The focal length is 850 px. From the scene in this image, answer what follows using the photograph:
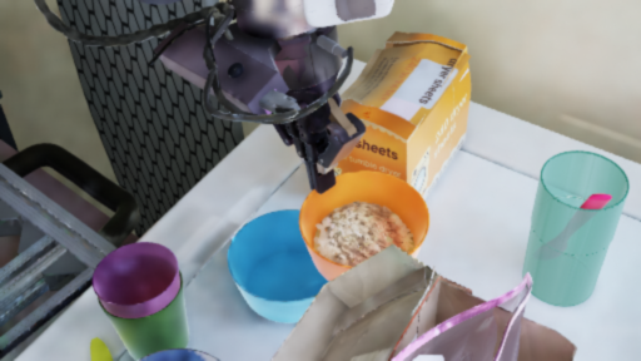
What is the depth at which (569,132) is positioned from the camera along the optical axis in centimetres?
109.7

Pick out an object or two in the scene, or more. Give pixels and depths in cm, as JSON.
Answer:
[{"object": "green cup", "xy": [144, 336], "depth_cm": 76.4}, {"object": "purple cup", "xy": [118, 282], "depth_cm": 79.6}, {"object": "teal tumbler", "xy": [576, 243], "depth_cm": 77.0}, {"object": "orange bowl", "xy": [384, 192], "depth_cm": 82.2}]

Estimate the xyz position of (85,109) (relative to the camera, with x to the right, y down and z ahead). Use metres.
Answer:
(-0.486, -0.147, 1.771)

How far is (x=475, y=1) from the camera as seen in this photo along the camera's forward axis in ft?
3.46

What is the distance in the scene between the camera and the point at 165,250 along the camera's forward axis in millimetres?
778

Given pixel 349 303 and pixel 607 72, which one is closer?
pixel 349 303

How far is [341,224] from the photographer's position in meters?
0.80

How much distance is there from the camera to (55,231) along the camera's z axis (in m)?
0.99

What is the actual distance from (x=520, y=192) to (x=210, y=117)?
0.61 meters

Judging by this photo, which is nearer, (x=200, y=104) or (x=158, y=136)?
(x=200, y=104)

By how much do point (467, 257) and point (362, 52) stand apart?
432 millimetres

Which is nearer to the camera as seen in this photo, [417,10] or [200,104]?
[417,10]

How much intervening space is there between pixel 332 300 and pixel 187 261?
28.1 centimetres

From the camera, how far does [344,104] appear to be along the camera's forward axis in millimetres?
864

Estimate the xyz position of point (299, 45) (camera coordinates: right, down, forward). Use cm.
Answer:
(-1.6, -10.7, 68.0)

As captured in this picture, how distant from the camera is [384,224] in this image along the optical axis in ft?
2.63

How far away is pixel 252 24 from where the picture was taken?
66.9 cm

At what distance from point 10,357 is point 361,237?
0.39 metres
